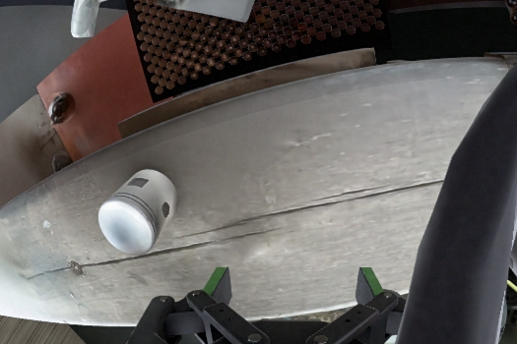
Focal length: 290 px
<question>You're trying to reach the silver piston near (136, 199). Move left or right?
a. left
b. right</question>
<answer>a. left</answer>
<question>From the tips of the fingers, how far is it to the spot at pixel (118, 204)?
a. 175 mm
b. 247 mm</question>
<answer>a. 175 mm</answer>
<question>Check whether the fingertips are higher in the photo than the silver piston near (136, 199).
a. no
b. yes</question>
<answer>a. no</answer>
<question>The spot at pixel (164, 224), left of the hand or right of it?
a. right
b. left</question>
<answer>b. left</answer>
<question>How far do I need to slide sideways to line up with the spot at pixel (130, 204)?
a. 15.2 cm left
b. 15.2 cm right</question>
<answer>a. 15.2 cm left</answer>
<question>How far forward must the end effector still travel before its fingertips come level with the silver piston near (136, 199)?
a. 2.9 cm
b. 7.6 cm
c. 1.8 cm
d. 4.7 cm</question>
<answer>d. 4.7 cm</answer>
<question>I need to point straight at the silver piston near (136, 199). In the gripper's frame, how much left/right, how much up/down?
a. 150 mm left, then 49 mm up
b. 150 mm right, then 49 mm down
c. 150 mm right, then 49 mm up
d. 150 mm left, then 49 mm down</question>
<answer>a. 150 mm left, then 49 mm up</answer>
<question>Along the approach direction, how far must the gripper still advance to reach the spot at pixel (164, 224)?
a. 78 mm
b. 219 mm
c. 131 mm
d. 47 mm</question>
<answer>a. 78 mm</answer>
